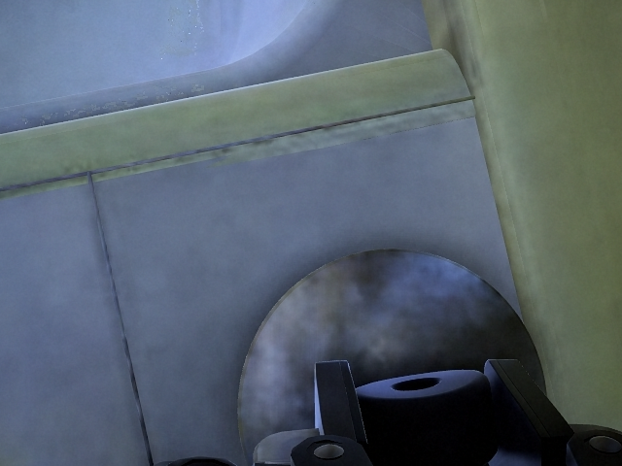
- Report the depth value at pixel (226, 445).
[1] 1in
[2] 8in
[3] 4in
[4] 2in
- 2
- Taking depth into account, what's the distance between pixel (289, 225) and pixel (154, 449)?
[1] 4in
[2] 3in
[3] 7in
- 2
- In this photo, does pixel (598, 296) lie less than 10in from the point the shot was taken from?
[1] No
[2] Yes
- 2
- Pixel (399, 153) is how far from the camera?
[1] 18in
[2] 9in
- 2
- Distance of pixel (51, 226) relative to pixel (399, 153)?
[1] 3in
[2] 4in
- 2
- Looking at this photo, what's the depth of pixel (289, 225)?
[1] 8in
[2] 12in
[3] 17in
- 1
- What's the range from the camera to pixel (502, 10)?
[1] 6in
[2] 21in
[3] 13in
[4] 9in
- 4
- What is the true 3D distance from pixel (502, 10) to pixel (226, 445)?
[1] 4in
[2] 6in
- 2
